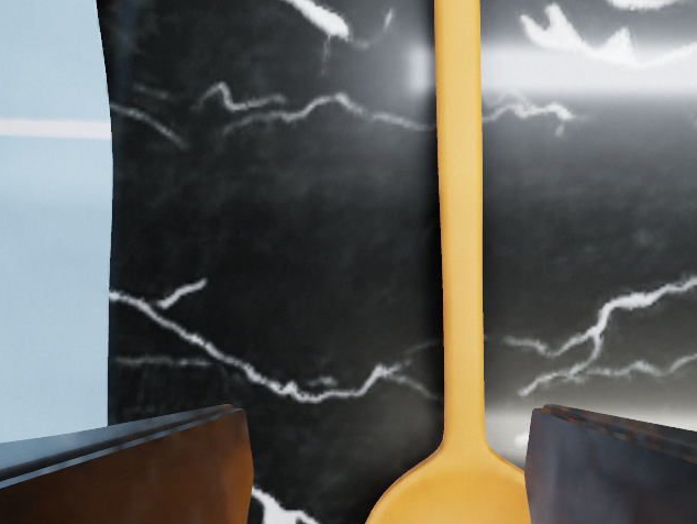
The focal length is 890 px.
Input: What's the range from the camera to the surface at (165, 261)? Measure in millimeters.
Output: 176mm.
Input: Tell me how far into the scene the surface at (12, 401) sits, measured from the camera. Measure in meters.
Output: 0.180m.
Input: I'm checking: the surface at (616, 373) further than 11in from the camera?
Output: No.
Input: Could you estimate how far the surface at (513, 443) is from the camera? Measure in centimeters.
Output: 17.1cm.
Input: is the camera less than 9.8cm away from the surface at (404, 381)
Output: No.
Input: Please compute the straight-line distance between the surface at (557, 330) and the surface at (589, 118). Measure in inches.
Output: 1.6in.
